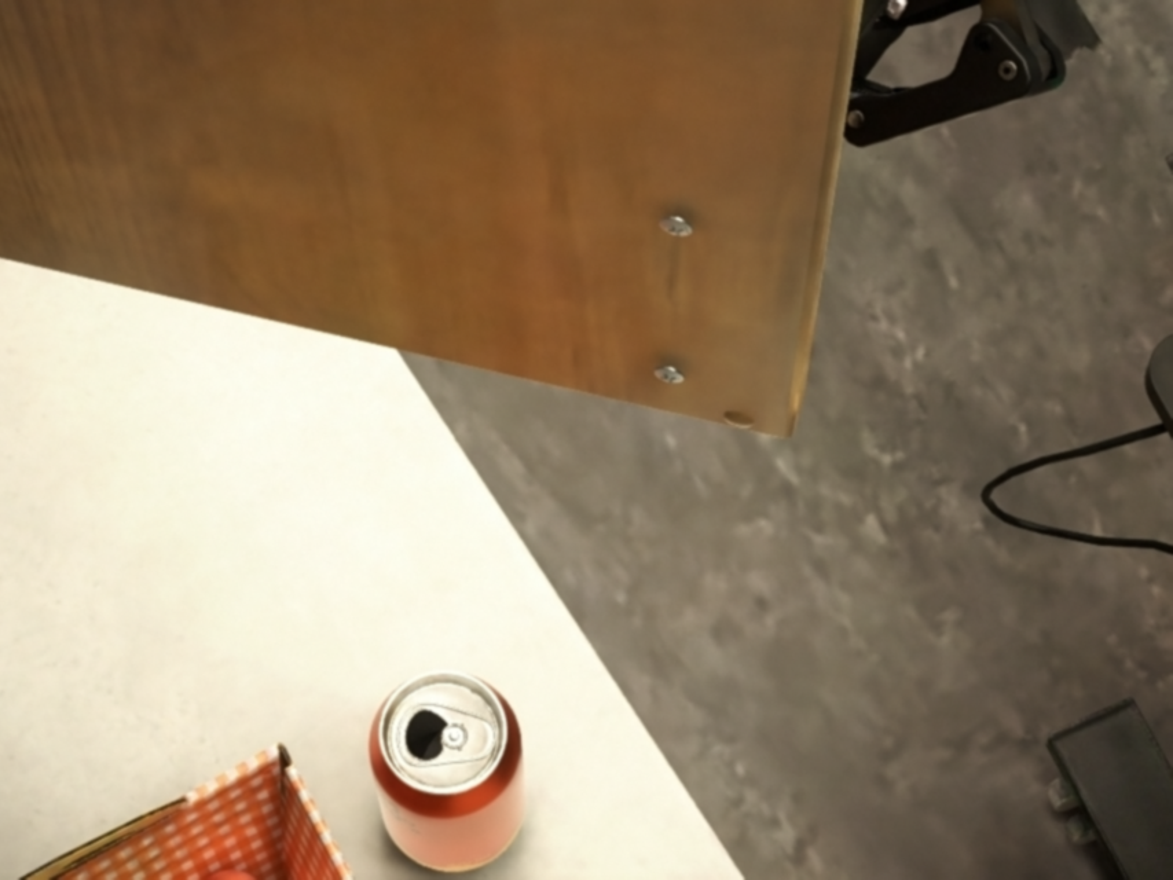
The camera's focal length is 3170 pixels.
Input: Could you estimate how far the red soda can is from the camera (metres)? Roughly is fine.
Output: 1.3 m.
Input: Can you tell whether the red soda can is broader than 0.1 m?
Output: No.
